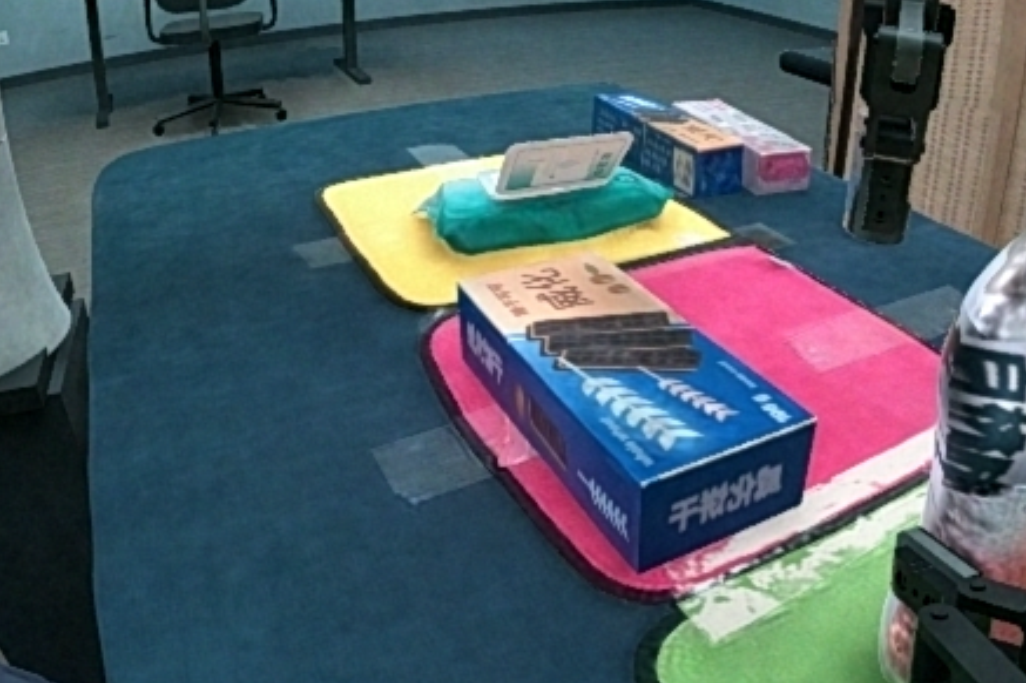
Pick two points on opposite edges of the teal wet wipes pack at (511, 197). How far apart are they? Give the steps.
Physical size ≈ 19.7 cm
Edge pixels: (413, 211), (647, 178)
Apparent size = √((647 - 413)² + (211 - 178)²) = 236 px
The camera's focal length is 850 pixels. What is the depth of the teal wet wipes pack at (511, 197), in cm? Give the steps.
Depth = focal length × physical size / apparent size = 850 × 19.7 / 236 = 71.0 cm
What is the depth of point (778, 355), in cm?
52.4
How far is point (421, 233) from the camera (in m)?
0.678
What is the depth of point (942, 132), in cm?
139.9
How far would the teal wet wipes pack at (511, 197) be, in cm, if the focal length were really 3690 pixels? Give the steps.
Depth = focal length × physical size / apparent size = 3690 × 19.7 / 236 = 308.0 cm
